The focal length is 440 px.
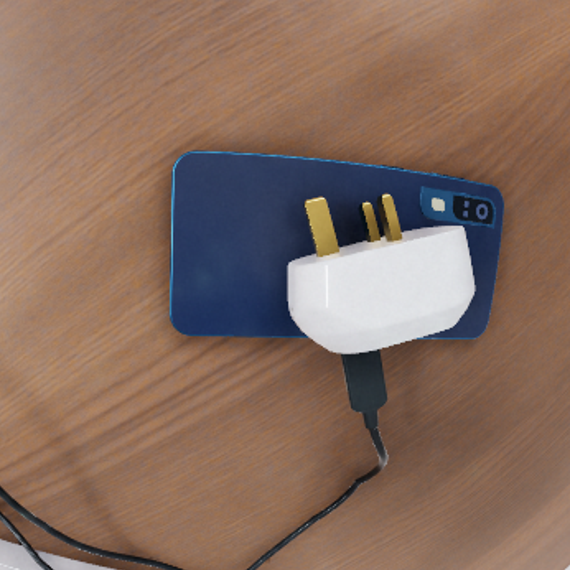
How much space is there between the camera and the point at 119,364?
182 millimetres

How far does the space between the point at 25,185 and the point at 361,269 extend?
5.36 inches

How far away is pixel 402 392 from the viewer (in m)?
0.22

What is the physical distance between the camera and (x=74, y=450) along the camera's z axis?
0.608 feet

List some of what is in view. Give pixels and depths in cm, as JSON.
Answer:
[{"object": "large usb plug", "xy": [364, 369], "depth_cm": 16.8}, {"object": "white charger plug adapter", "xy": [391, 279], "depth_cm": 13.9}, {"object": "black charging cable", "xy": [9, 501], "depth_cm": 15.0}]

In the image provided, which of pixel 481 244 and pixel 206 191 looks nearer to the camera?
pixel 206 191

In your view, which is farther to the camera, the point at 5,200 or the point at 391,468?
the point at 391,468

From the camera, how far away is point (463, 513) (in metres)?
0.25

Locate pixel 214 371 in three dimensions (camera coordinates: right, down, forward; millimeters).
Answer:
(-31, 39, 193)

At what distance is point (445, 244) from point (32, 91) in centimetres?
16.9

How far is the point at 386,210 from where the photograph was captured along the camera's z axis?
0.485ft

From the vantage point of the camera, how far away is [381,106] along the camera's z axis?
0.609ft

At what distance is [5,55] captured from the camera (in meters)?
0.14

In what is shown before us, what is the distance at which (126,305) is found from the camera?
17.7cm

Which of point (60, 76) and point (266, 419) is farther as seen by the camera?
point (266, 419)

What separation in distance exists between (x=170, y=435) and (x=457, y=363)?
0.499ft

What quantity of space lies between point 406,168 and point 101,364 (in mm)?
164

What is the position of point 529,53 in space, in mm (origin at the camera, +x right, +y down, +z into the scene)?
(142, -126, 199)
